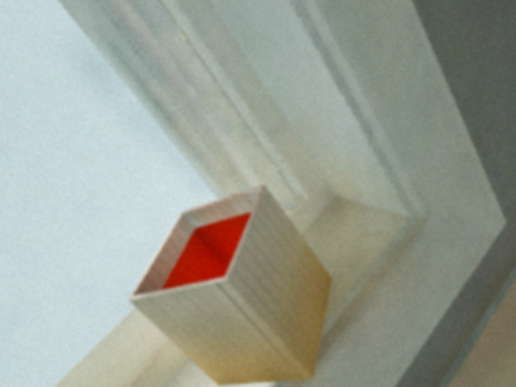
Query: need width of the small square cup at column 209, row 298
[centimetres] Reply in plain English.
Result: Measured across, the small square cup at column 209, row 298 comes to 11.1 centimeters.
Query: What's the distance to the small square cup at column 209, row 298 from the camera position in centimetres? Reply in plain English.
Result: From the look of it, the small square cup at column 209, row 298 is 20.7 centimeters from the camera.
